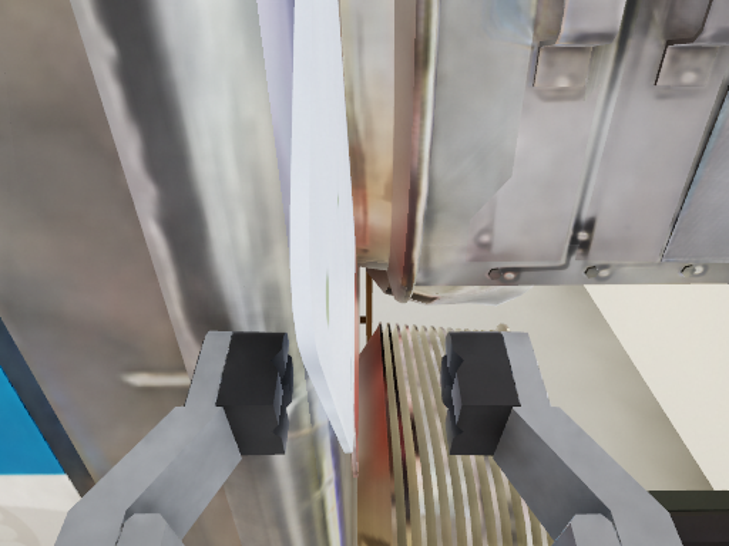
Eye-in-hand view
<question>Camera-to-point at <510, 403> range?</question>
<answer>The point at <510, 403> has a depth from the camera of 3.2 inches.</answer>
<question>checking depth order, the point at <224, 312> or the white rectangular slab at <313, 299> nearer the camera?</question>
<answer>Of the white rectangular slab at <313, 299> and the point at <224, 312>, the one nearer the lens is the white rectangular slab at <313, 299>.</answer>
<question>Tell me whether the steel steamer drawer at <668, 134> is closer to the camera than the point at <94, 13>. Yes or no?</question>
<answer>No.</answer>
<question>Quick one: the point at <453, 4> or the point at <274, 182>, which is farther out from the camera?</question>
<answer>Of the two, the point at <274, 182> and the point at <453, 4>, the farther is the point at <453, 4>.</answer>
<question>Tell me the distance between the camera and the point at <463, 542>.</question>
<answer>From the look of it, the point at <463, 542> is 8.3 inches from the camera.</answer>
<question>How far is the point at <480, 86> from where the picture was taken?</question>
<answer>The point at <480, 86> has a depth from the camera of 9.1 inches.</answer>
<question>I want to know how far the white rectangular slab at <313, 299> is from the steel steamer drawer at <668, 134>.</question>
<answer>The estimated distance from the steel steamer drawer at <668, 134> to the white rectangular slab at <313, 299> is 10.0 inches.</answer>
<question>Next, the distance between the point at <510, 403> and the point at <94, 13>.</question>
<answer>distance from the point at <510, 403> to the point at <94, 13> is roughly 3.5 inches</answer>
